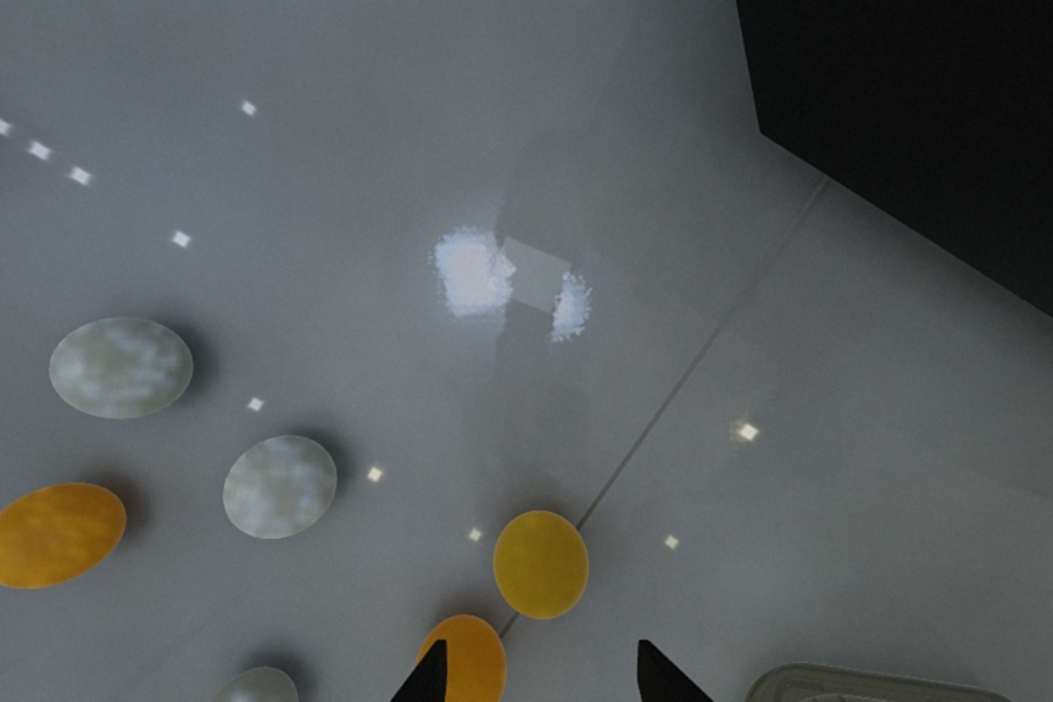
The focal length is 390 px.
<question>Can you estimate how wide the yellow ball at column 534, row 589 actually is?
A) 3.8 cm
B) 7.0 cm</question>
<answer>A)</answer>
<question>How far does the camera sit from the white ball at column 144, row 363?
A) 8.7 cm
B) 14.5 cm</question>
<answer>B)</answer>
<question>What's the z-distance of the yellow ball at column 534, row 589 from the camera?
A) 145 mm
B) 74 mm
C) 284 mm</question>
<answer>A)</answer>
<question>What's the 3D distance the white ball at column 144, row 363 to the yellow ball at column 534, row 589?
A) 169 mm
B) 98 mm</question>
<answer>A)</answer>
